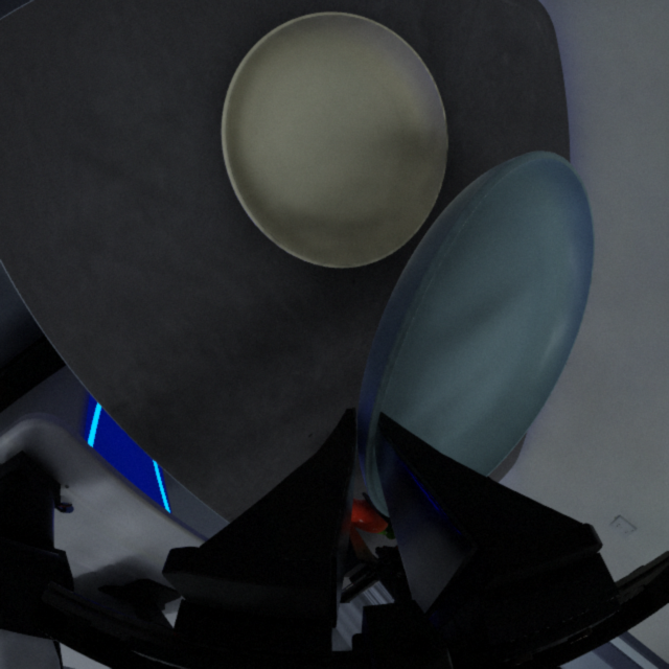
I'm trying to figure out how much farther back point (169, 446) is than the blue plate at (494, 297). Any idea?
Answer: 11.8 centimetres.
From where the camera stands, is point (124, 211) or the beige plate at (366, 136) closer?
Answer: Point (124, 211).
Estimate depth: point (323, 151).
Answer: 21.6 centimetres.
